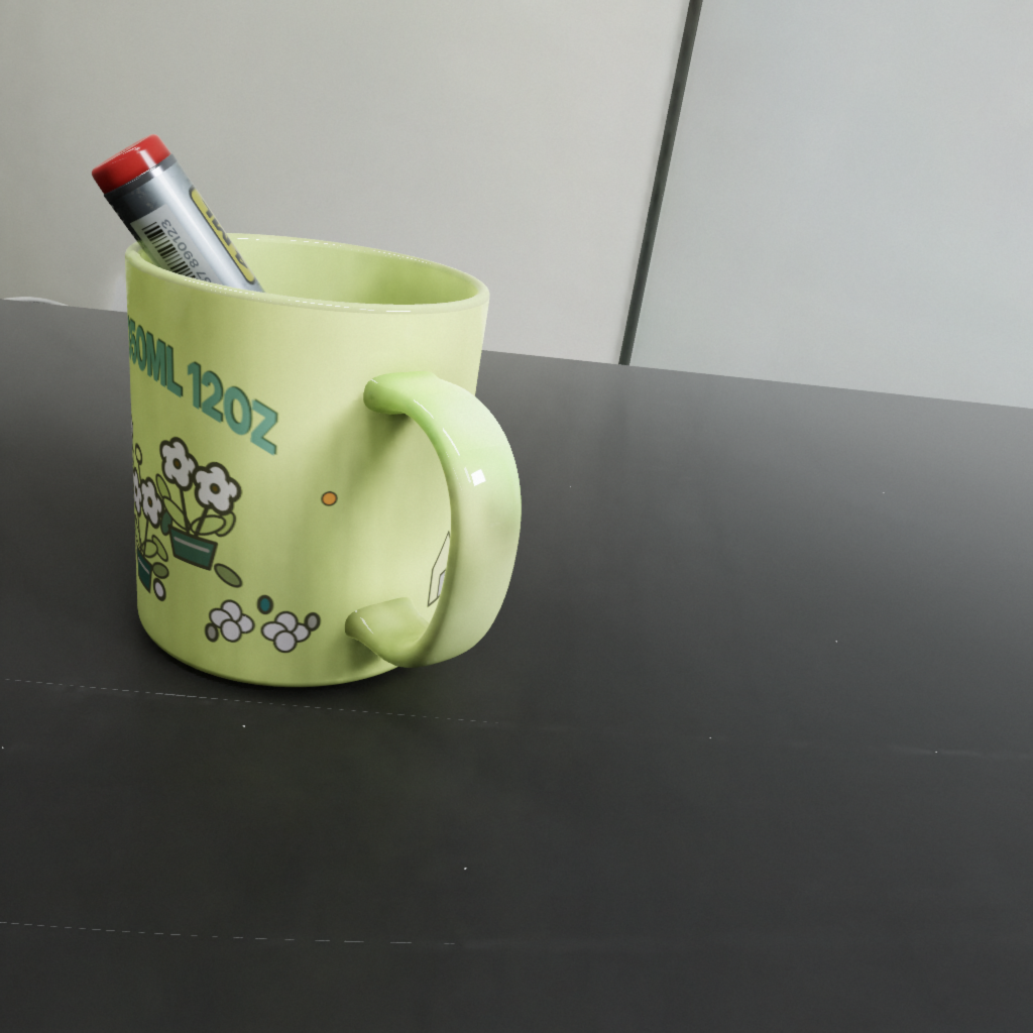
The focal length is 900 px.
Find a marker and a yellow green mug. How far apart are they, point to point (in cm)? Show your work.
Marker: pixel (158, 184), depth ~ 19.6 cm
Yellow green mug: pixel (379, 529), depth ~ 21.1 cm
Gap in the image plane ~ 8.8 cm
Depth gap = 21.1 - 19.6 = 1.5 cm
Total distance = sqrt(gap in the image plane**2 + depth gap**2) = sqrt(8.8**2 + 1.5**2) = 8.9 cm
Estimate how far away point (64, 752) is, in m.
0.192
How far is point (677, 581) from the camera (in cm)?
31.0
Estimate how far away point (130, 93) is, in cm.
148.6
